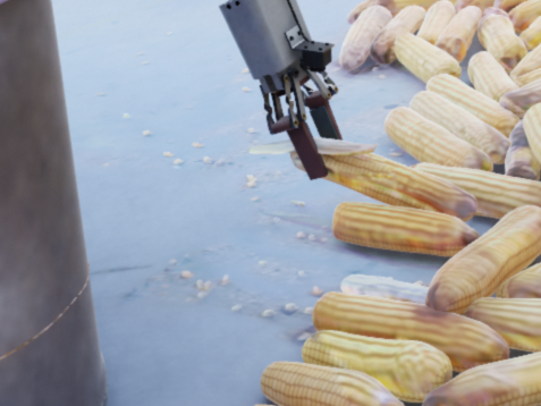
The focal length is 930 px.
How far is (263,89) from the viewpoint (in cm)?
94.1

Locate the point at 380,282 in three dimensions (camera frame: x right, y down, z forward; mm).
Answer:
(101, 74, 850)

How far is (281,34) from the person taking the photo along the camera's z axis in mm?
929

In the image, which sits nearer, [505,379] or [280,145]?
[505,379]

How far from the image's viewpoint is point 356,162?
37.86 inches

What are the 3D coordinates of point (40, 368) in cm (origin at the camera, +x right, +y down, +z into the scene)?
(-16.2, 11.6, 66.0)

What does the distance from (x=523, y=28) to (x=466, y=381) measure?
96.0 centimetres

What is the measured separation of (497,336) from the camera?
732mm

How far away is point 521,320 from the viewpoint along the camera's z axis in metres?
0.746

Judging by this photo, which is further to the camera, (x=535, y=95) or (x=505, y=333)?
(x=535, y=95)

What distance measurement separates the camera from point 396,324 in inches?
29.83

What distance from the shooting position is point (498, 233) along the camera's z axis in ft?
2.751

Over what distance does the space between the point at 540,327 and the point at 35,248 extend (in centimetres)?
39.6

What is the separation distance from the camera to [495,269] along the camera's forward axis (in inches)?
31.25

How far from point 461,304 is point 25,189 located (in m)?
0.362

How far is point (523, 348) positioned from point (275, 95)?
368 millimetres

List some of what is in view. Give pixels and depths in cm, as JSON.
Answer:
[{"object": "ear", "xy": [373, 183], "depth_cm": 95.3}]

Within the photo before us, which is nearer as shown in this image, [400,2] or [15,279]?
[15,279]
